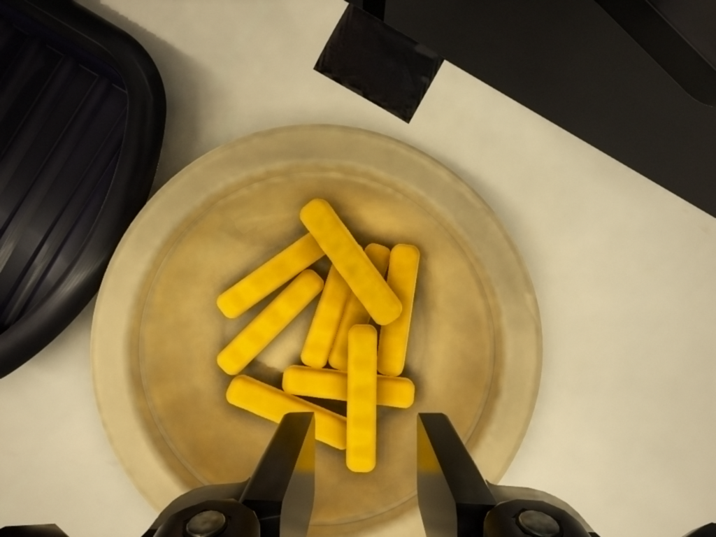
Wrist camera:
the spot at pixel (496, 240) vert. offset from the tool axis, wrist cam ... up 5.5cm
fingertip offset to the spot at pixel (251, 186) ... left 4.0cm, up 7.5cm and forward 4.8cm
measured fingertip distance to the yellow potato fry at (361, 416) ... 5.4cm
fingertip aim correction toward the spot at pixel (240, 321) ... left 5.3cm and up 2.2cm
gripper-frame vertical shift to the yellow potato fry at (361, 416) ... down 1.1cm
